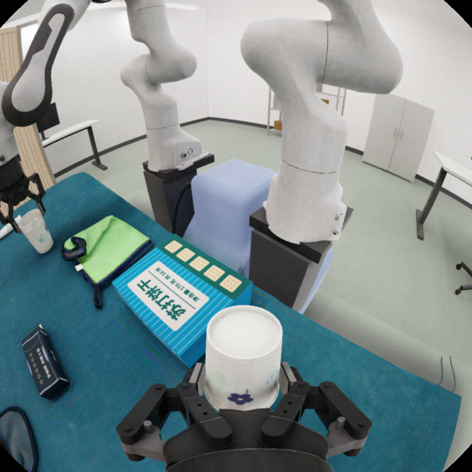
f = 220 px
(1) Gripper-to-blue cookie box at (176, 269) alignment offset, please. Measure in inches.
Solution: left: 3.5 inches; up: 3.4 inches
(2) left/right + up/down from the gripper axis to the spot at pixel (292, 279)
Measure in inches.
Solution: right: 4.5 inches; up: 2.2 inches
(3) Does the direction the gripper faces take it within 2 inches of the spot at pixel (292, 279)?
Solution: no
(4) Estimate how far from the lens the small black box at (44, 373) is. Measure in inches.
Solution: 7.0 inches
